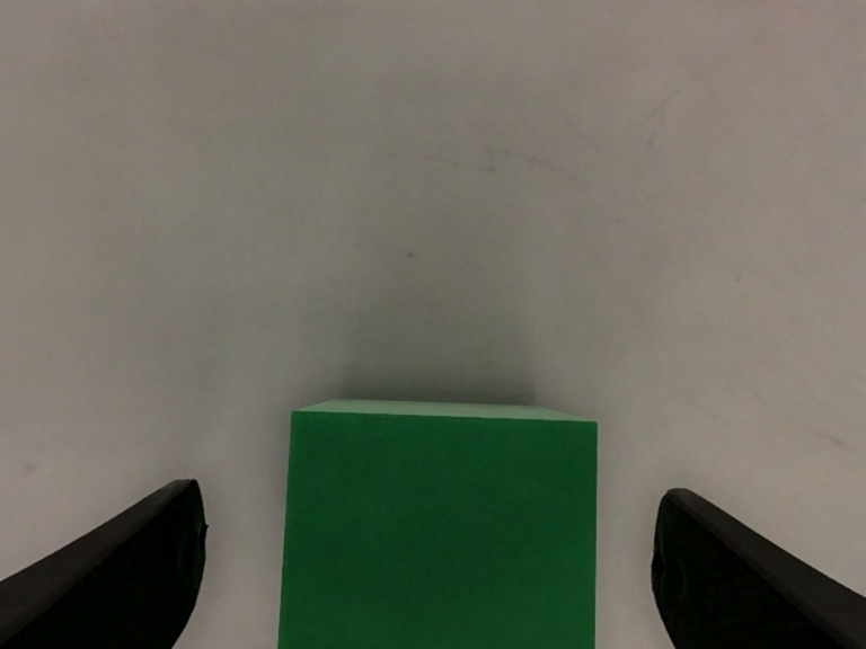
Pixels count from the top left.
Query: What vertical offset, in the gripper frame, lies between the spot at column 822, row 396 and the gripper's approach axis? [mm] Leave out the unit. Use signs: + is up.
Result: 14
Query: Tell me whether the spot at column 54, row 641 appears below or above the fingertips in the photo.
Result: below
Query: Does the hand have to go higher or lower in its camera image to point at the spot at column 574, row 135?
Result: up
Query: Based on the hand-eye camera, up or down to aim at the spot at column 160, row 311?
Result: up
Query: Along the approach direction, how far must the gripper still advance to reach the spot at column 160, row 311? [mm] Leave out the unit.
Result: 42
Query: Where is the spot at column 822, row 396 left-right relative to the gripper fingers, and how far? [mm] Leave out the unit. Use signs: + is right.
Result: 99
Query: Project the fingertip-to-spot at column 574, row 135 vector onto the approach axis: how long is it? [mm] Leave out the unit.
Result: 62
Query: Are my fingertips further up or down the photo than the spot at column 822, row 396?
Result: down
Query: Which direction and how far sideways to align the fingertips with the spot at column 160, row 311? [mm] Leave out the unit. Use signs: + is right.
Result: -67
